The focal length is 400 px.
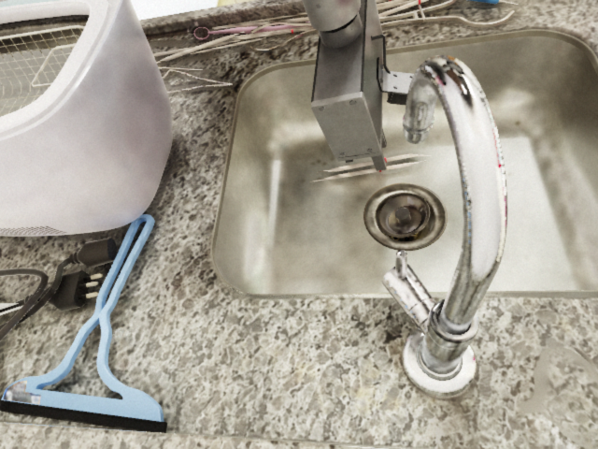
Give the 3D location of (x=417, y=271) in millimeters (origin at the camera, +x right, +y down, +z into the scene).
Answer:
(133, 53, 458)

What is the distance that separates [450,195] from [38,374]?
0.475m

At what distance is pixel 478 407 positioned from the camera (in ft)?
0.894

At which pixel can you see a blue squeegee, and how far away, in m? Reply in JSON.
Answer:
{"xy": [136, 404], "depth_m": 0.298}

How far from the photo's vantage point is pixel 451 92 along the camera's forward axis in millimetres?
161

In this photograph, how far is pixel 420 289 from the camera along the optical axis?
0.263 metres

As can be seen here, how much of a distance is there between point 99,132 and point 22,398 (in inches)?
8.84

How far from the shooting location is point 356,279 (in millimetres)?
464

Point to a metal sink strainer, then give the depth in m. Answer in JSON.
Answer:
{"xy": [396, 220], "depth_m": 0.514}

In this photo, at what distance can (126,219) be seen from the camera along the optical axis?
1.242 feet

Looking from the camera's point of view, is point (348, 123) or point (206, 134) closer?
point (348, 123)

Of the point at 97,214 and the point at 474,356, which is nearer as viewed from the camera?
the point at 474,356

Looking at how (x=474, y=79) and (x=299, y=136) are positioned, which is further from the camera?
(x=299, y=136)

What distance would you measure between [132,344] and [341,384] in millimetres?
180

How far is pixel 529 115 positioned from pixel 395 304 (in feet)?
1.178

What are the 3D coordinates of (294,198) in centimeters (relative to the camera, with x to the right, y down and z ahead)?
(-0.6, -3.4, 53.4)

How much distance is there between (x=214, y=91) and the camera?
1.613 ft

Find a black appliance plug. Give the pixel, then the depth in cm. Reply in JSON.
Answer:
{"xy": [104, 249], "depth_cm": 36.3}

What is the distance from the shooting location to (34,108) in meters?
0.263

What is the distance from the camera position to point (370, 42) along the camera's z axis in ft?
1.183

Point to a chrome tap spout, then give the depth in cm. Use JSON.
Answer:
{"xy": [467, 126], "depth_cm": 15.3}
